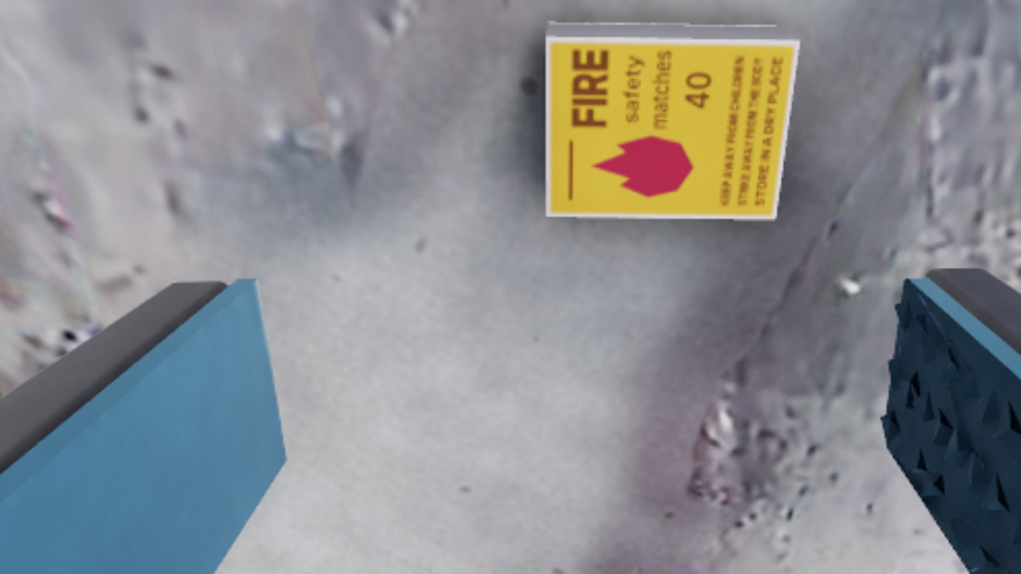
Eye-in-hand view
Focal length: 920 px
How wide does the hand have to open to take the yellow matchbox in centimeters?

5 centimeters

Find the depth of the yellow matchbox. Measure in centimeters.

18 centimeters

